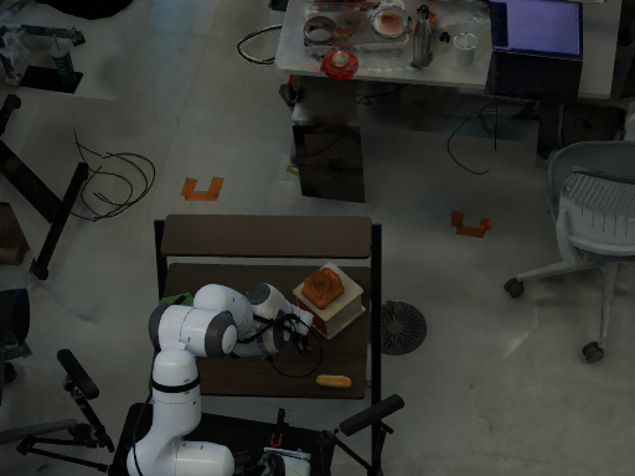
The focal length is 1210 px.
<question>quick q: the point at [485, 224] farther from cam than the light grey chair at [578, 189]? Yes or no?</question>
<answer>Yes.</answer>
<question>Is the point at [458, 155] nearer the camera than the orange plush toy at [318, 291] is? Yes or no?</question>
<answer>No.</answer>
<question>In this photo, does the yellow toy bread at [341, 382] lie less than 20 ft from the point the shot was taken from? Yes or no?</question>
<answer>Yes.</answer>
<question>Which of the point at [311, 450] and the point at [87, 290] is the camera farther from?</question>
<answer>point at [87, 290]</answer>
